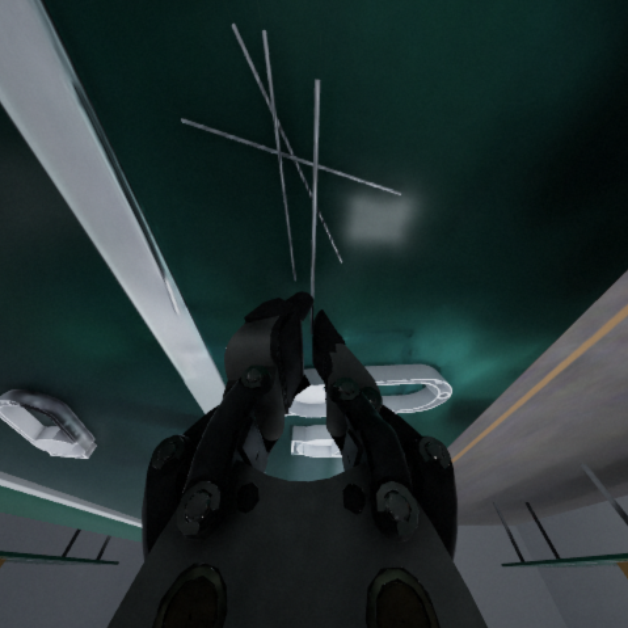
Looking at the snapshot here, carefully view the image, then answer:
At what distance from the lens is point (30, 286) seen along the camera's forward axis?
0.16m

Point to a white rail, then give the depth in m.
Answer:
[49,118], 0.092 m

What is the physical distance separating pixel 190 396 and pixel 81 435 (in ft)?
0.65

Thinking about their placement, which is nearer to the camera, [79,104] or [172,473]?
[172,473]

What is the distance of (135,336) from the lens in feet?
0.64

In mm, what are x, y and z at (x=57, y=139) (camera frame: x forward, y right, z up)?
(97, -116, 79)

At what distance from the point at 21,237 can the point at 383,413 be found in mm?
234

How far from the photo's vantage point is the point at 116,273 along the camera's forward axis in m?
0.14

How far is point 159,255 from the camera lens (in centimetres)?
13.4

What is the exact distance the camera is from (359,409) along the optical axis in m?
0.07

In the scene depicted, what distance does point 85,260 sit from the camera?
0.15 m

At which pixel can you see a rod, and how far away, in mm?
(314, 249), 94 mm

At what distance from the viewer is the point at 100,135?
3.78 inches

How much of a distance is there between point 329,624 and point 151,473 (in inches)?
2.19

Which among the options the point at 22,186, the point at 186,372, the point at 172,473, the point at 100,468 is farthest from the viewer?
the point at 100,468

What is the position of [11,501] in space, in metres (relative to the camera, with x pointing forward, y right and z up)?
(0.597, -0.806, -0.496)

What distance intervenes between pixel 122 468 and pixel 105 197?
1.831 feet

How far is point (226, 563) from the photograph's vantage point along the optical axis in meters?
0.05

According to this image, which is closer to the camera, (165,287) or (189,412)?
(165,287)
